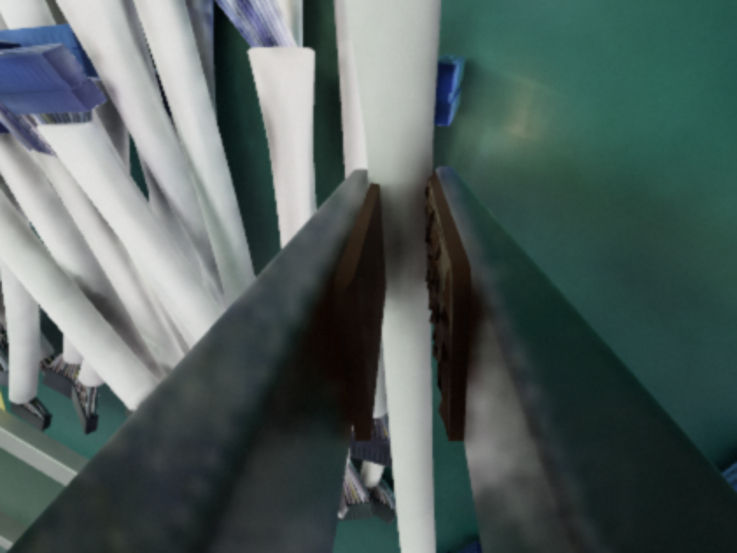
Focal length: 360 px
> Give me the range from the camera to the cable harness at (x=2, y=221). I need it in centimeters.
That's 14.7 centimeters.
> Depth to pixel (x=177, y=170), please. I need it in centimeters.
I'd say 13.0 centimeters.
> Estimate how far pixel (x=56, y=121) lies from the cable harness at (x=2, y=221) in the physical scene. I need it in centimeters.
They're about 6.7 centimeters apart.
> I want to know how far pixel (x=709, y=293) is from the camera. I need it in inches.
4.1 inches, roughly.
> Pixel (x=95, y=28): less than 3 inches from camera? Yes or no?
no
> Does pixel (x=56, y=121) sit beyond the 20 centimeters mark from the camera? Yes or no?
no
